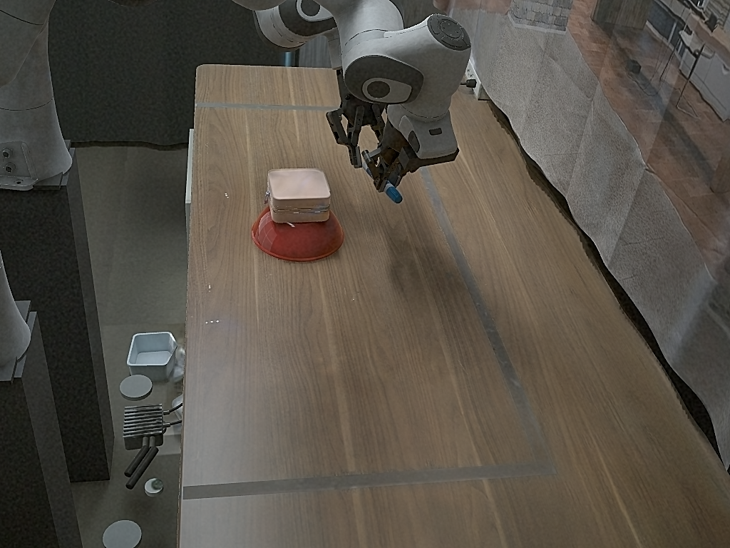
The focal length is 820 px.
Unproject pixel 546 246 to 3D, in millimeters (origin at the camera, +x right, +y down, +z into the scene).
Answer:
(335, -51, 1521)

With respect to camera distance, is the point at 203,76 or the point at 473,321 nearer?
the point at 473,321

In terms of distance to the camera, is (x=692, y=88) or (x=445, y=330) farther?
(x=445, y=330)

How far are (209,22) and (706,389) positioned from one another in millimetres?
2445

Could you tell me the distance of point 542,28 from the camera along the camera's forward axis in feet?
5.29

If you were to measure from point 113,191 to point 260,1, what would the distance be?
7.247ft

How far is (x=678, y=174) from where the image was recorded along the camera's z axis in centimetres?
116.4

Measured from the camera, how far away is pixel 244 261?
1.40m

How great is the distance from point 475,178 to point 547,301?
39.6cm

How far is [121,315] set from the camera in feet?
8.36

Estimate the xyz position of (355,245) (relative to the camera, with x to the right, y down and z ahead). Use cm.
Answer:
(-1.7, -5.0, 146.6)

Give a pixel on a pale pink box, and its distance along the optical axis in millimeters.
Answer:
(309, 197), 1386 millimeters

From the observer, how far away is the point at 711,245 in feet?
3.57

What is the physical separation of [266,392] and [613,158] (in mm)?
675

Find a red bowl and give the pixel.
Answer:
(326,238)

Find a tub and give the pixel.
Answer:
[147, 359]

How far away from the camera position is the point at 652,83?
1230mm

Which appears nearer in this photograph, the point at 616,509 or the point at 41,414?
the point at 616,509

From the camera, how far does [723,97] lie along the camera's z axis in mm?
1060

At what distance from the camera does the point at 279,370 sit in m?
1.20
